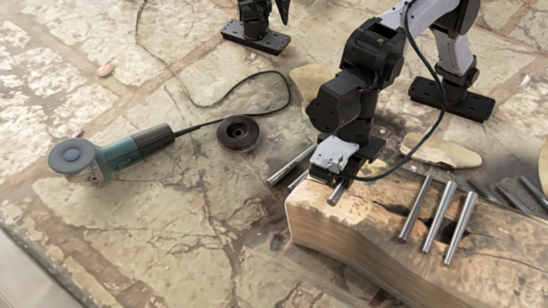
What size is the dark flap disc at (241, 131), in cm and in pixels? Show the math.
True size ≈ 10.6 cm
Opposite edges: (215, 131), (259, 131)
Size in the image = 259 - 215 = 44 px
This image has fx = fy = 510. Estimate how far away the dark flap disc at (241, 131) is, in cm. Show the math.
Depth = focal length · true size / size in the image = 510 · 10.6 / 44 = 122.9 cm
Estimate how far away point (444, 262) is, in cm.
83.8
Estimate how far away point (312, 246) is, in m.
1.028
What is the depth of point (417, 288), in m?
0.889
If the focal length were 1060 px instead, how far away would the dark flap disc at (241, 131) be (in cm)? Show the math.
Depth = focal length · true size / size in the image = 1060 · 10.6 / 44 = 255.4 cm
